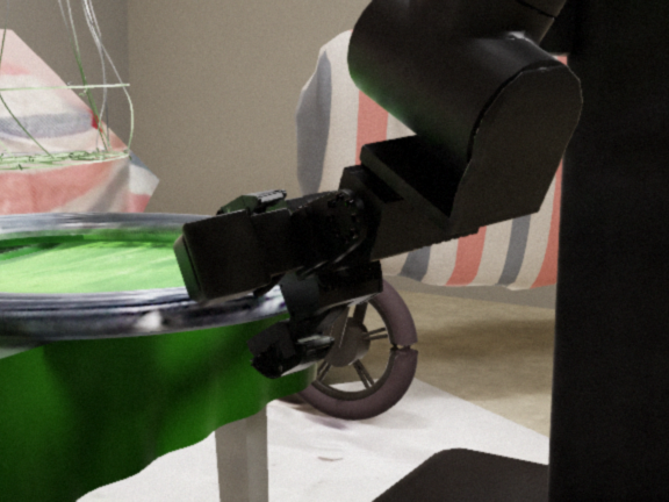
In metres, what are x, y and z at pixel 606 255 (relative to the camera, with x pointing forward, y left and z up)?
(0.915, -0.233, -0.003)

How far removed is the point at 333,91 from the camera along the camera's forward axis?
2141 mm

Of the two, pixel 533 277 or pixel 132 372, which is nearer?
pixel 132 372

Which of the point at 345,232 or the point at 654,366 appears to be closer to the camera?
the point at 345,232

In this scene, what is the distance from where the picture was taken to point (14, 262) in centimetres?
103.3

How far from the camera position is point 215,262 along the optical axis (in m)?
0.629

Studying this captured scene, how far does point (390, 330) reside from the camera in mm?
2168

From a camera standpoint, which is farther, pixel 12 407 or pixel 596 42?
pixel 596 42

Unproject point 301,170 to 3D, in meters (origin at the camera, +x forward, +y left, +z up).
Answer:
(2.284, 0.071, 0.174)

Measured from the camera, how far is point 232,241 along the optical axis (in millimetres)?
637

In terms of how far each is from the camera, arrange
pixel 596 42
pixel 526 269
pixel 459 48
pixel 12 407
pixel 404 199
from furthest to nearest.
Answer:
pixel 526 269, pixel 596 42, pixel 12 407, pixel 404 199, pixel 459 48

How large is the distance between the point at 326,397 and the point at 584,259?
1390mm

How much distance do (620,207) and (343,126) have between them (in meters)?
1.294

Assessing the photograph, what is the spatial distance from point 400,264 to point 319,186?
23.9 cm

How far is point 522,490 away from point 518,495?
1.5 centimetres

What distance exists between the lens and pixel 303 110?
7.403 ft

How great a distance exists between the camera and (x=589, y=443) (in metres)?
0.947

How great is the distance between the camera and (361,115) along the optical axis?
2.157 meters

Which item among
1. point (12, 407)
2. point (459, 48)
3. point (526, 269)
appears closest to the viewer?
point (459, 48)

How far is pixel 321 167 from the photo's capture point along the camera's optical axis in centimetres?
221.5

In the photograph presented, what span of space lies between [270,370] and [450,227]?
0.279m

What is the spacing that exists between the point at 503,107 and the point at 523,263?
1821mm

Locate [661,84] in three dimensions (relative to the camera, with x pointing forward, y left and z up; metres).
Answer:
(0.872, -0.266, 0.136)
